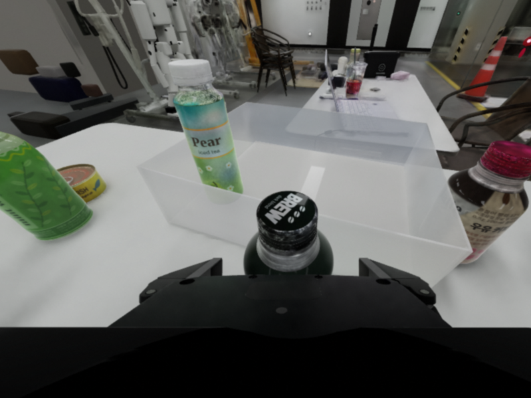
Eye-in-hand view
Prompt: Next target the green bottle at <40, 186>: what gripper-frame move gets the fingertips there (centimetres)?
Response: To get to the green bottle at <40, 186>: 28.4 cm left, 6.8 cm up and 6.8 cm forward.

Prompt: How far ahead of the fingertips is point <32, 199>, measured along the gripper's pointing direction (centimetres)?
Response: Roughly 6.6 cm.

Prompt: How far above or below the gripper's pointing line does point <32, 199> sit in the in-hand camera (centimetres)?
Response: It's 5.4 cm up.

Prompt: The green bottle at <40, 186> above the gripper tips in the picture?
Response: Yes.

